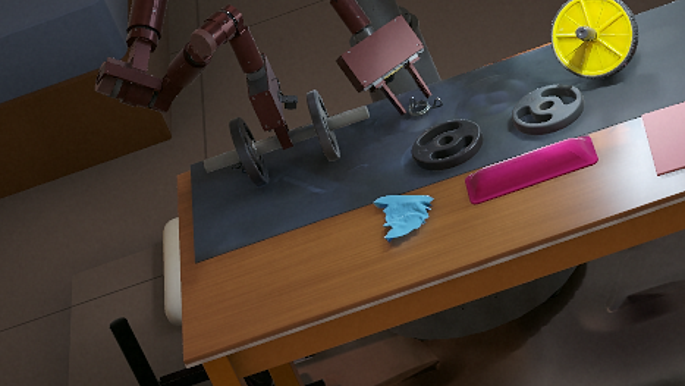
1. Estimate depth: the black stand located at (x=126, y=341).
About 4.91 m
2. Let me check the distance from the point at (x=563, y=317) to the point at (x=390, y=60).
About 0.88 m
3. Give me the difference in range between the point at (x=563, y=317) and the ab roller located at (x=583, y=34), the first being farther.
About 0.79 m
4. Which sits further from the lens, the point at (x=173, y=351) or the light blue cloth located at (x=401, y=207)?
The point at (x=173, y=351)
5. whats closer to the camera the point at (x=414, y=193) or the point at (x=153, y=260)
The point at (x=414, y=193)
